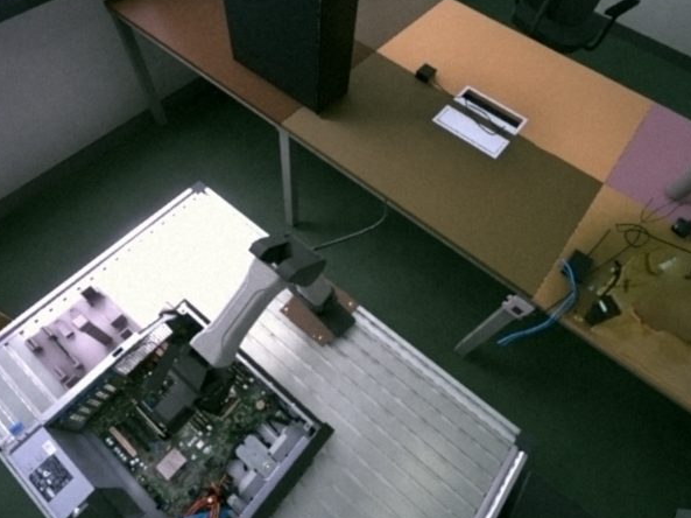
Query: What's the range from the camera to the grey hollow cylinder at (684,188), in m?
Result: ~1.44 m.
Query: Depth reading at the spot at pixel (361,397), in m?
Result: ~1.01 m.
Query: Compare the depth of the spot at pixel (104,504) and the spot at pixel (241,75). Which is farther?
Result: The spot at pixel (241,75).
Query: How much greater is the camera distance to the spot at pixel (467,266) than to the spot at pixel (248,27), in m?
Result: ~0.72 m.
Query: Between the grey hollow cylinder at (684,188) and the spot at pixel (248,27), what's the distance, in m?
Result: ~1.65 m.
